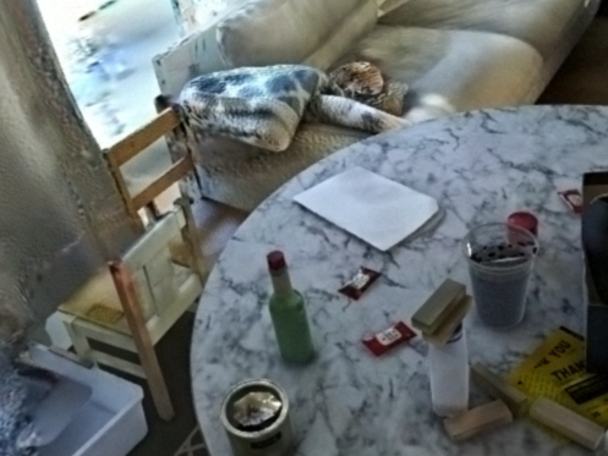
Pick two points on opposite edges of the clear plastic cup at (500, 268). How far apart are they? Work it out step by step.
Physical span ≈ 14.2 cm
Endpoints: (500, 222), (500, 328)
Span in pixels = 328 - 222 = 106 px
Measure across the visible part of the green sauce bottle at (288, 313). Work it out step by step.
Physical span ≈ 4.8 cm
Endpoints: (271, 318), (306, 309)
Span in pixels = √((306 - 271)² + (318 - 309)²) = 36 px
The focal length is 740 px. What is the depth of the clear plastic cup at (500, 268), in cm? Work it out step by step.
Distance = focal length · physical span / span in pixels = 740 · 14.2 / 106 = 99.1 cm
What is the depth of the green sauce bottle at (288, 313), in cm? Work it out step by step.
Distance = focal length · physical span / span in pixels = 740 · 4.8 / 36 = 98.7 cm
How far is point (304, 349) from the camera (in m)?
1.00
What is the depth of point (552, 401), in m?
0.86
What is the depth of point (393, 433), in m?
0.89
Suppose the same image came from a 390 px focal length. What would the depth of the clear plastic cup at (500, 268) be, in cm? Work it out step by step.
Distance = focal length · physical span / span in pixels = 390 · 14.2 / 106 = 52.2 cm
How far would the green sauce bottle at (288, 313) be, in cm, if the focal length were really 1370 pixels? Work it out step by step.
Distance = focal length · physical span / span in pixels = 1370 · 4.8 / 36 = 182.7 cm
